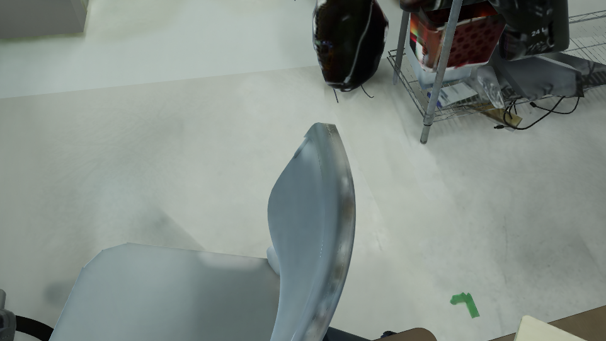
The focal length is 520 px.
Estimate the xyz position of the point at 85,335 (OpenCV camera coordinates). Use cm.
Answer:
(-39.7, 30.0, 94.9)

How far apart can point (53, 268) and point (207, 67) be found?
0.991 metres

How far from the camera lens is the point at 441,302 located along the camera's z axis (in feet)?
4.887

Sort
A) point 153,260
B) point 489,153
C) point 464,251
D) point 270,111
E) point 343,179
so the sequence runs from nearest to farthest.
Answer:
point 343,179
point 153,260
point 464,251
point 489,153
point 270,111

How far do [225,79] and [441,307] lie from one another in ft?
3.950

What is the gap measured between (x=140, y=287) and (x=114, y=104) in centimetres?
118.6

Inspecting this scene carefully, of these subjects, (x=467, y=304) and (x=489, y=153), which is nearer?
(x=467, y=304)

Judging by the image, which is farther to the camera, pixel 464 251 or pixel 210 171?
pixel 210 171

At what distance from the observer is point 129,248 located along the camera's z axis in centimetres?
107.4

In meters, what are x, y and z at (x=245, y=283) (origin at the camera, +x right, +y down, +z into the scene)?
(-0.113, 0.220, 1.021)

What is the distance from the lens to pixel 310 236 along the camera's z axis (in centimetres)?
67.3

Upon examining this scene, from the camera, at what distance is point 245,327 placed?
3.155ft

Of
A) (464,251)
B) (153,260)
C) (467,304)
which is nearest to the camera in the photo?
(153,260)

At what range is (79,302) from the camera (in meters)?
0.995

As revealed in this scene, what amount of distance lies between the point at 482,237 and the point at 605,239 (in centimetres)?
37.6

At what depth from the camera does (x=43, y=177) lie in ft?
5.850

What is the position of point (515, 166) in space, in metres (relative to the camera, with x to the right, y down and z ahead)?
(0.731, -0.015, 1.808)

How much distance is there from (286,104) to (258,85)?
159 millimetres

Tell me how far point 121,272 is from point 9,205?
2.998ft

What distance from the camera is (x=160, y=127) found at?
1931mm

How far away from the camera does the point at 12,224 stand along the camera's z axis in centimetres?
166.1

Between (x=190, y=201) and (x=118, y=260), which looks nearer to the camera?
(x=118, y=260)

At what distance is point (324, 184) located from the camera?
0.655m
